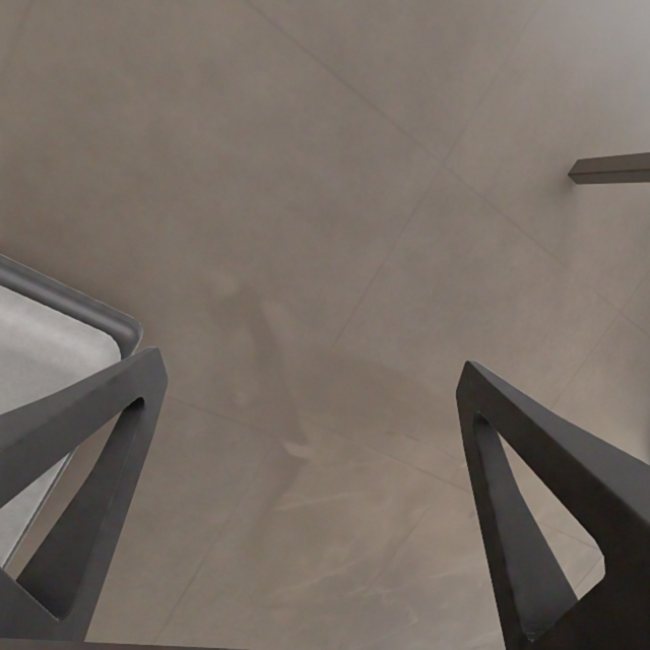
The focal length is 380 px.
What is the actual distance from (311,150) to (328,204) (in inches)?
3.48

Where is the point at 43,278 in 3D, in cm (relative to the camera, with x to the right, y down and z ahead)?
(-37.4, -6.1, 50.9)

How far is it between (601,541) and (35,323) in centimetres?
52.6

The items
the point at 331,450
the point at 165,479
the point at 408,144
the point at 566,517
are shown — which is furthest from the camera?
the point at 566,517

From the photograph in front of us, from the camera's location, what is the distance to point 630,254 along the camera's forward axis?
0.871m

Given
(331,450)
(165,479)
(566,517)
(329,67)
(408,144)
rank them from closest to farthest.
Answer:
(329,67) < (408,144) < (165,479) < (331,450) < (566,517)

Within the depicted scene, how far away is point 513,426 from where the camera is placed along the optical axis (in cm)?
8.3

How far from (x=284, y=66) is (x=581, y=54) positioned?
547mm

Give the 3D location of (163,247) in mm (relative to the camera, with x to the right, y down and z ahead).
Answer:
(-257, -123, 608)

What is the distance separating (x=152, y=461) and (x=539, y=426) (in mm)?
773

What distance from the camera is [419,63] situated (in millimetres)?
625

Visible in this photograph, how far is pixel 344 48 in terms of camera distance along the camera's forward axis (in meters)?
0.589

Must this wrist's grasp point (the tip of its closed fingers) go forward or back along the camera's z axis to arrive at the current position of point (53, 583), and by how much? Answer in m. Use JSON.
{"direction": "back", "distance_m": 0.032}

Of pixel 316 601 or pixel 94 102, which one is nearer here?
pixel 94 102

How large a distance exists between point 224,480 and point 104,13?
77.4 cm

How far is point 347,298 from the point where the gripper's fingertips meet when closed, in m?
0.609

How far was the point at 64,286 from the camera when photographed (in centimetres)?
52.4

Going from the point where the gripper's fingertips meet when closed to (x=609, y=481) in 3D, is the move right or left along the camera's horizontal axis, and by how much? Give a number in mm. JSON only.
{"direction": "right", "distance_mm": 47}

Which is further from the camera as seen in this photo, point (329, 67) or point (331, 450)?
point (331, 450)

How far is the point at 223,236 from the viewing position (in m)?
0.627

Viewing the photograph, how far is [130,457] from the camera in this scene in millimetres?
99

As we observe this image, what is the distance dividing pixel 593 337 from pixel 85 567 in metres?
1.090

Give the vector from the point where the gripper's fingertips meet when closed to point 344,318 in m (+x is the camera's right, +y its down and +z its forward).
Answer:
(0.042, -0.026, 0.615)

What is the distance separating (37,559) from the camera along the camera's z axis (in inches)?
3.36

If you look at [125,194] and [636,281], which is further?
[636,281]

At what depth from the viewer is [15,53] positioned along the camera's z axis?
0.491 m

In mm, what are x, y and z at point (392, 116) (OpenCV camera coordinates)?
(113, -348, 639)
